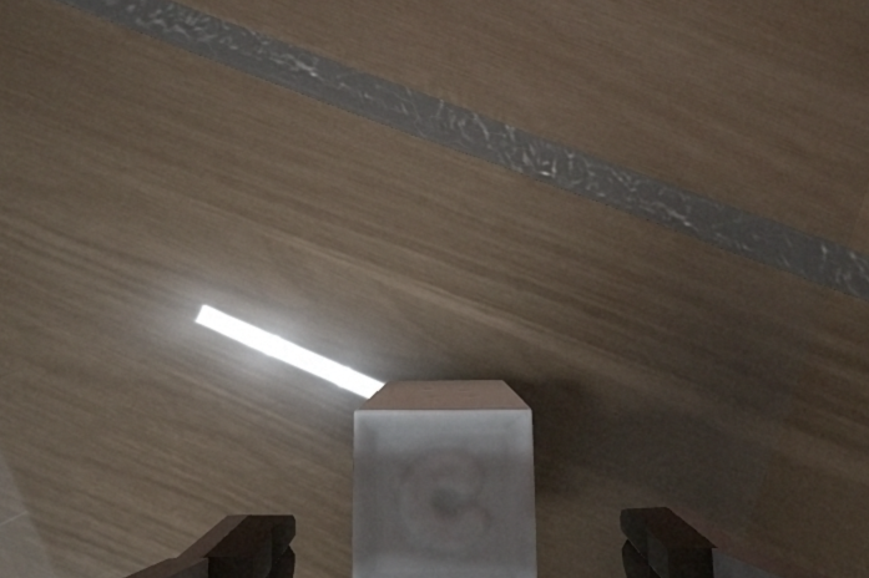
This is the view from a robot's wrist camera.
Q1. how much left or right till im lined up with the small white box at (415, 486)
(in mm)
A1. left by 12 millimeters

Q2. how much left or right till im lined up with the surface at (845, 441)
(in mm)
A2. right by 172 millimeters

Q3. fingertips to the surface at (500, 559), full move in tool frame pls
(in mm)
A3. right by 12 millimeters, down by 13 millimeters and forward by 13 millimeters

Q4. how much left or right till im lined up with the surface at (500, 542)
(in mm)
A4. right by 12 millimeters

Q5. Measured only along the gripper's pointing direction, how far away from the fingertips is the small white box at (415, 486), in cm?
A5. 1.0 centimeters

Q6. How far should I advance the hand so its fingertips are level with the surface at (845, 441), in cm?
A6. 6.3 centimeters

